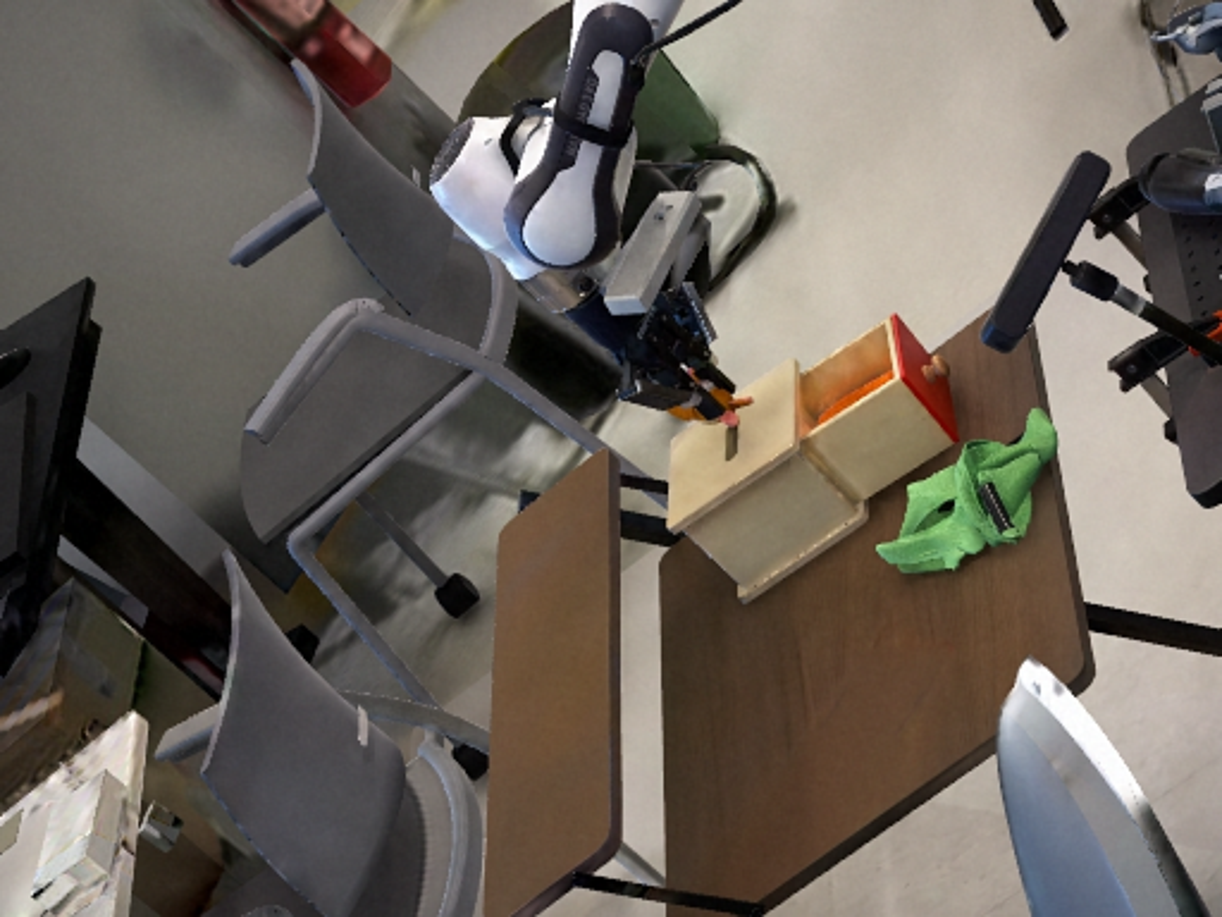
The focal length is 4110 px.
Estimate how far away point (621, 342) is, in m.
3.67
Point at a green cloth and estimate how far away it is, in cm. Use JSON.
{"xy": [1003, 476], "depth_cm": 354.1}
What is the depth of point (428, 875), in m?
4.47
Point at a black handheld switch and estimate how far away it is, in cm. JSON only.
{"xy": [1199, 182], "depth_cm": 348.5}
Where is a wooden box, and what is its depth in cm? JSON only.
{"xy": [772, 483], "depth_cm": 371.3}
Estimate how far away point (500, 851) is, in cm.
351.3
